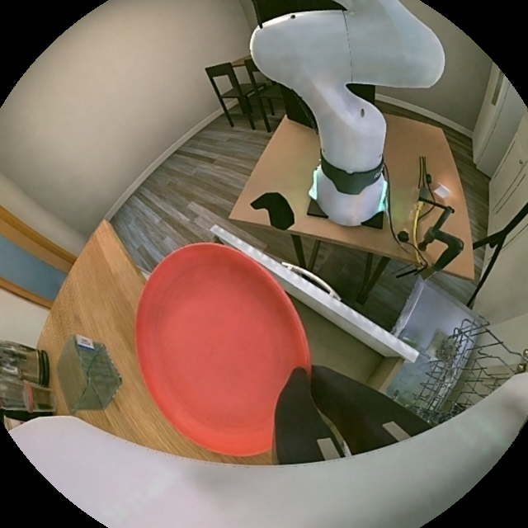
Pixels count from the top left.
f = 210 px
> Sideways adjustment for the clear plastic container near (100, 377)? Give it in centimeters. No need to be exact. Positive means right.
-27
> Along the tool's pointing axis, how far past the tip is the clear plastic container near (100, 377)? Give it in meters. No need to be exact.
0.10
